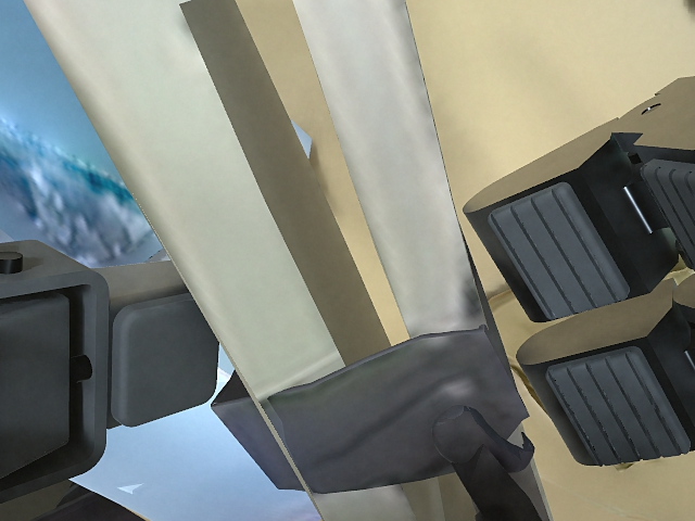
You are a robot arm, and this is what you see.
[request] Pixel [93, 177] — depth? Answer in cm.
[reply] 30.2 cm
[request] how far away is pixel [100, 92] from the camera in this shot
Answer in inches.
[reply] 3.7 in
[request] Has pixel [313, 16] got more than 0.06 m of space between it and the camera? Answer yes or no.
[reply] yes
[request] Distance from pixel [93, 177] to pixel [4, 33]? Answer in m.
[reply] 0.061 m
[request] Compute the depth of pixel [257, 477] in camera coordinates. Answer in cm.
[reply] 38.2 cm
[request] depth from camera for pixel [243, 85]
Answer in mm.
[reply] 115 mm
